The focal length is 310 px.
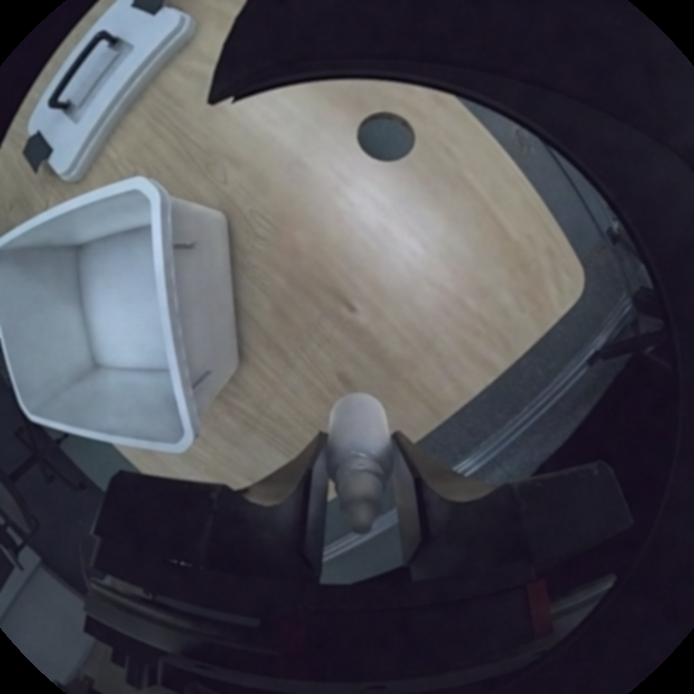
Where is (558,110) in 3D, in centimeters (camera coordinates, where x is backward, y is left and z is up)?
(-1.1, -1.2, 1.3)

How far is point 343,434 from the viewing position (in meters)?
0.128

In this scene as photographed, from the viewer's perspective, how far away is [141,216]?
7.98 inches

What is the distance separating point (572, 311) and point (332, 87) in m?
1.055

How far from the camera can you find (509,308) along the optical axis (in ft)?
0.895

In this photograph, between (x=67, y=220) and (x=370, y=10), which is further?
(x=67, y=220)

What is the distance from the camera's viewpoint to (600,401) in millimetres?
981

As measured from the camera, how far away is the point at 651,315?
2.493 ft

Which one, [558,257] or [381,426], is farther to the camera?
[558,257]

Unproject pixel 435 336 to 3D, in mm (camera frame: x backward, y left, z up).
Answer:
(-284, -84, 10)

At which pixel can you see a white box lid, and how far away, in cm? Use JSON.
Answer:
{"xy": [86, 117], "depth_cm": 18.3}

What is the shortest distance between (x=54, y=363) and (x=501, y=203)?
0.493 metres

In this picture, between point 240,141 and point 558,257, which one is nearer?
point 240,141

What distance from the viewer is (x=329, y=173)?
240mm

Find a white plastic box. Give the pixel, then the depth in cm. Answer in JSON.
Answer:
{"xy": [110, 318], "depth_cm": 28.0}

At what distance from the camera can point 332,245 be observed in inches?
10.24

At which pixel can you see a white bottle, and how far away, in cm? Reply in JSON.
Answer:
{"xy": [358, 418], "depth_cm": 13.8}

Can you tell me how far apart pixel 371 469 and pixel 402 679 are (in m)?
0.090

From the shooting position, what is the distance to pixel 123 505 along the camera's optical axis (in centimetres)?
3.1

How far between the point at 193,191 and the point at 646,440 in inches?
54.08
